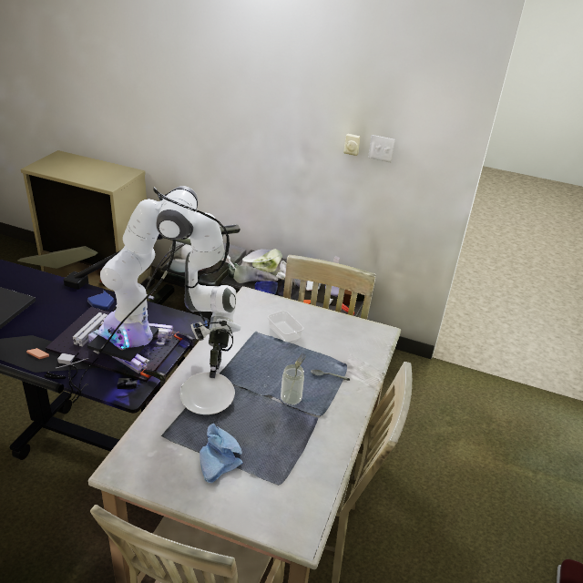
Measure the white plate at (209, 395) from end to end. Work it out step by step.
Real size ≈ 19.6 cm
Edge pixels: (180, 393), (234, 393)
Size in pixels = 234 - 180 = 54 px
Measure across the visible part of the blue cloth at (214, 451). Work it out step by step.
Real size ≈ 13.1 cm
Edge pixels: (200, 460), (234, 439)
Size in pixels = √((234 - 200)² + (460 - 439)²) = 40 px
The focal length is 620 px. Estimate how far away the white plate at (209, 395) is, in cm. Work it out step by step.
Depth = focal length · real size / size in pixels = 620 · 19.6 / 54 = 225.0 cm
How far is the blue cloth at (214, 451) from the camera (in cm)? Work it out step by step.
Depth = focal length · real size / size in pixels = 620 · 13.1 / 40 = 203.1 cm
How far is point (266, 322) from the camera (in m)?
2.678
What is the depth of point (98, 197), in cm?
363.1
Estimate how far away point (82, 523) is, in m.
2.663
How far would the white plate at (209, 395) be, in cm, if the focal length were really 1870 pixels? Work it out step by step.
Depth = focal length · real size / size in pixels = 1870 · 19.6 / 54 = 678.7 cm
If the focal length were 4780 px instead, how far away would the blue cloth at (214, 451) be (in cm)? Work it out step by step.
Depth = focal length · real size / size in pixels = 4780 · 13.1 / 40 = 1565.5 cm
